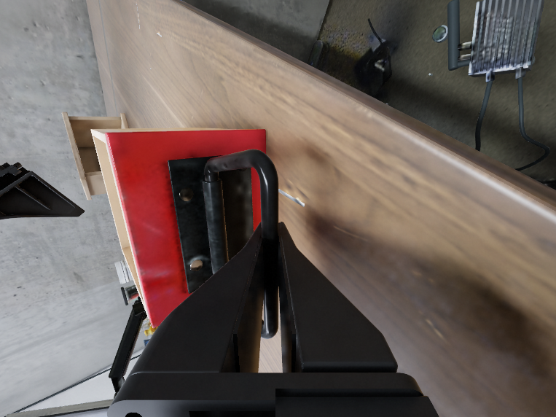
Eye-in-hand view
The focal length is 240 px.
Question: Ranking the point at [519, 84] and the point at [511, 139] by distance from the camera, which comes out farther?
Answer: the point at [511, 139]

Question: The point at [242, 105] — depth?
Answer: 0.174 m

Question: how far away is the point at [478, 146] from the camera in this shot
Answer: 0.459 m

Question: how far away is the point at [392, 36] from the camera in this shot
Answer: 0.878 m

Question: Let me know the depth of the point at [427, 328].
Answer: 0.103 m

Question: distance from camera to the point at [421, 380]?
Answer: 0.111 m

